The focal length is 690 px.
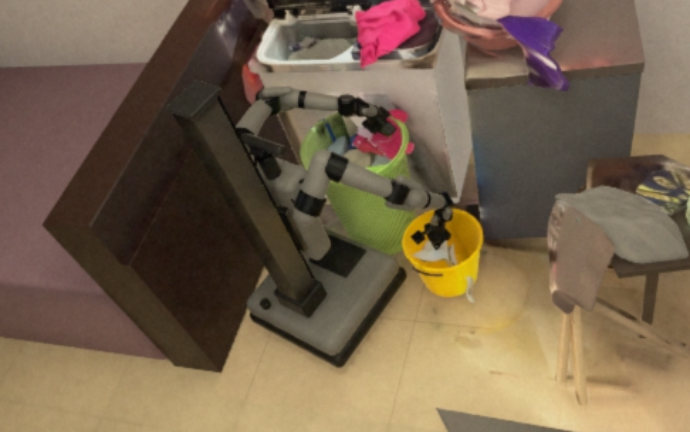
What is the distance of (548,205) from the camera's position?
8.829 feet

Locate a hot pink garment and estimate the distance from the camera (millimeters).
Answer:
[389,24], 2508 millimeters

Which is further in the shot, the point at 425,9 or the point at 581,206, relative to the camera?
the point at 425,9

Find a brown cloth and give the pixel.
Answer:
[571, 249]

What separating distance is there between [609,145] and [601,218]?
452mm

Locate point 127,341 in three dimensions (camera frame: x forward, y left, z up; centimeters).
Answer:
(290.5, 90.5, -52.4)

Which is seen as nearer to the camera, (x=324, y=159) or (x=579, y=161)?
(x=324, y=159)

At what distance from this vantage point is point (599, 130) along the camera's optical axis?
2.360m

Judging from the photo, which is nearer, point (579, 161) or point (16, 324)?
point (579, 161)

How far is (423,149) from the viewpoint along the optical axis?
113.18 inches

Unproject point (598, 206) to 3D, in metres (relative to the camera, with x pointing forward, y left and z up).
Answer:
(2.112, -0.782, 0.028)

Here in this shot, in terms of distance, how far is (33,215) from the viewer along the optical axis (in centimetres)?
297.8

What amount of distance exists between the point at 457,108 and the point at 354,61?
580 mm

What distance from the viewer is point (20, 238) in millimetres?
2903

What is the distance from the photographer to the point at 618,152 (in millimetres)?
2426

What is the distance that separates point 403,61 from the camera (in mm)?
2525

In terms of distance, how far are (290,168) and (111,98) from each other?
1474 millimetres

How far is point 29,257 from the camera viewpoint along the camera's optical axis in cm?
280.9

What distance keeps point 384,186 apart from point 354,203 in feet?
1.406
